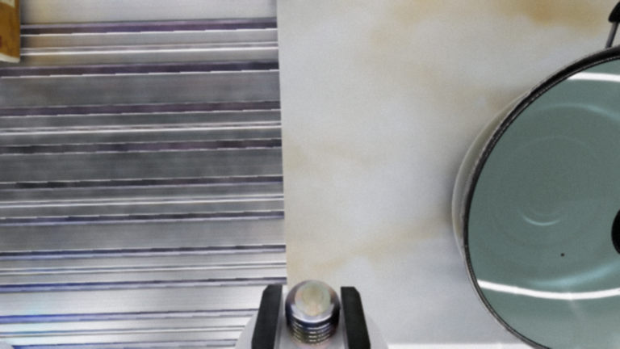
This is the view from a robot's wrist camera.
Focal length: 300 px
Prompt: The pot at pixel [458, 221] on the left side of the tool? Answer in JSON.
Response: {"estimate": false}

Prompt: With 30 cm more along my pointing direction, would I still be short of the pot? Answer in JSON.
Response: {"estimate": false}

